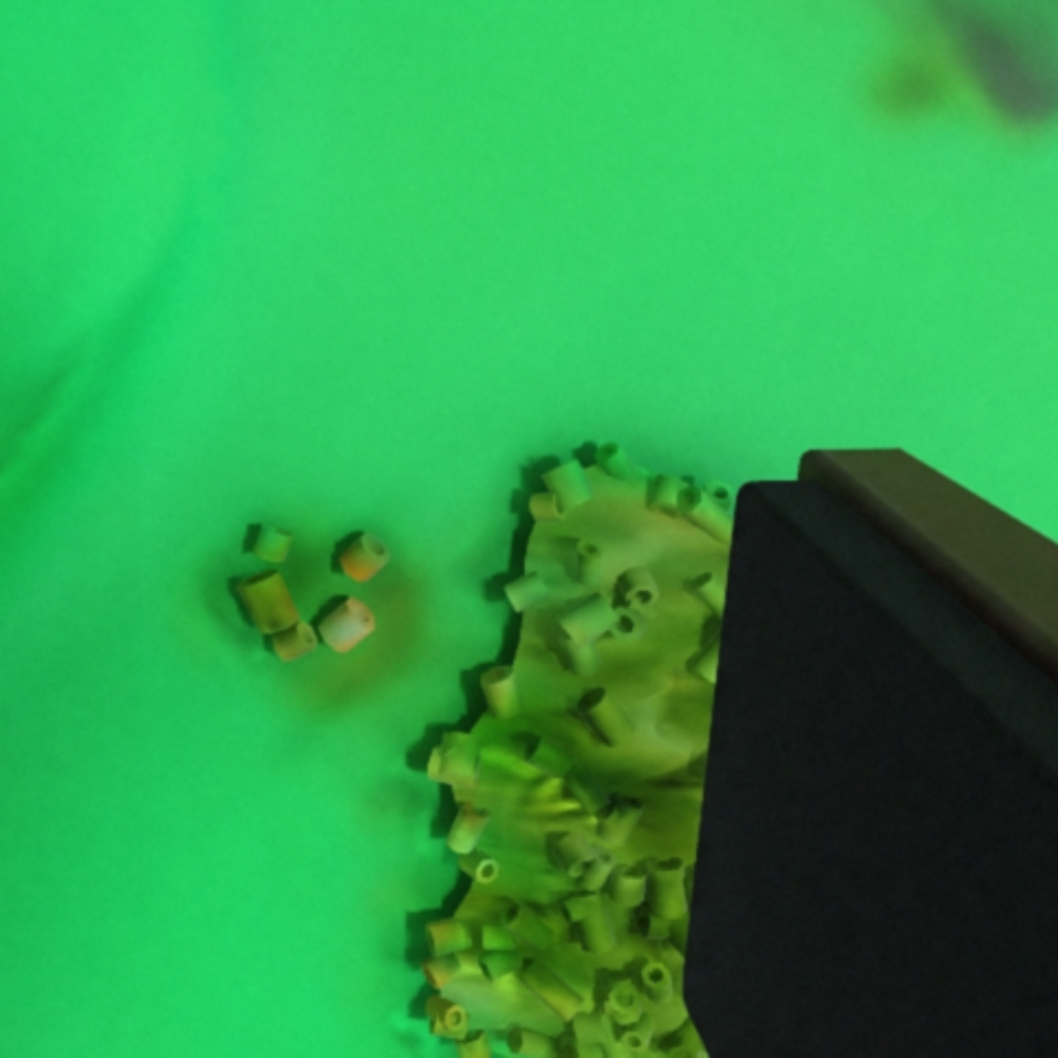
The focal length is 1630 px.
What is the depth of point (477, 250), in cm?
20.0
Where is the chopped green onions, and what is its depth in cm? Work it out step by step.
Location: (613, 776)
Endpoints: (511, 763), (669, 711)
Size in pixels = √((669 − 511)² + (763 − 711)²) = 166 px
Real size ≈ 2.1 cm
Distance from the camera = focal length × real size ÷ size in pixels = 1630 × 2.1 ÷ 166 = 20.6 cm
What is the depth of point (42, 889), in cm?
21.9
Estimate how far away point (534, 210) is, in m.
0.200
